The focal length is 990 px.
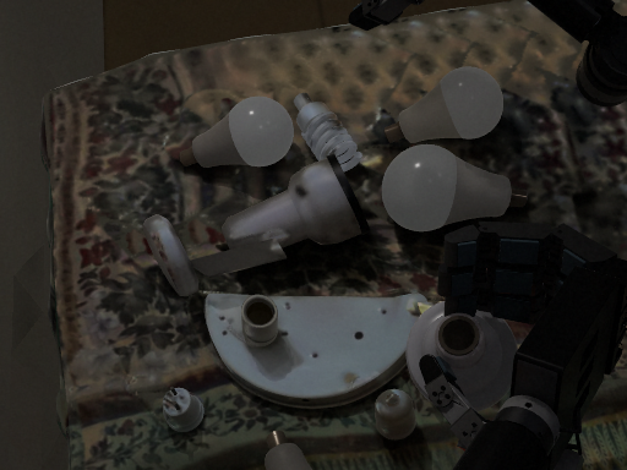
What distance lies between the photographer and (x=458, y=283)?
0.807 m

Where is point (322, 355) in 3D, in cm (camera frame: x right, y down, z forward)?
(1.0, 13.4, 110.6)

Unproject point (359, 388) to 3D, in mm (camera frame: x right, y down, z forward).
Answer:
(50, 168, 1083)

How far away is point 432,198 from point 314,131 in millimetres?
203

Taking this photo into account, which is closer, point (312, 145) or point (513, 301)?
point (513, 301)

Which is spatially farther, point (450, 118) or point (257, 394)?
point (450, 118)

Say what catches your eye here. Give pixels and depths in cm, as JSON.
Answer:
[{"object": "white fixture plate", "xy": [295, 356], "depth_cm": 110.9}, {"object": "white spotlight fixture", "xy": [301, 209], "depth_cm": 114.1}, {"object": "large white bulb", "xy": [432, 176], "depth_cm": 111.8}, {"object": "white spiral cfl bulb", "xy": [320, 115], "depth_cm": 124.2}, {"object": "white plug adapter", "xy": [191, 410], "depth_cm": 108.5}]

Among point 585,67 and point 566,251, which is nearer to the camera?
point 566,251

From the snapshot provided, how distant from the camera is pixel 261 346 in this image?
1114 mm

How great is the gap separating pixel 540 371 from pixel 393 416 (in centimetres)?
39.0

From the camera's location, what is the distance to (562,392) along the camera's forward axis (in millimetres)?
659

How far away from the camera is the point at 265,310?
1.110m

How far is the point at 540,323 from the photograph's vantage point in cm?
68.3

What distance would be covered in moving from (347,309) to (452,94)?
11.48 inches

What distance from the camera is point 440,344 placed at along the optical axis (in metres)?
0.812

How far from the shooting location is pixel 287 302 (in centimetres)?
114.4

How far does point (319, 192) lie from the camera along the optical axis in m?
1.132

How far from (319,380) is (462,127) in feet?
1.172
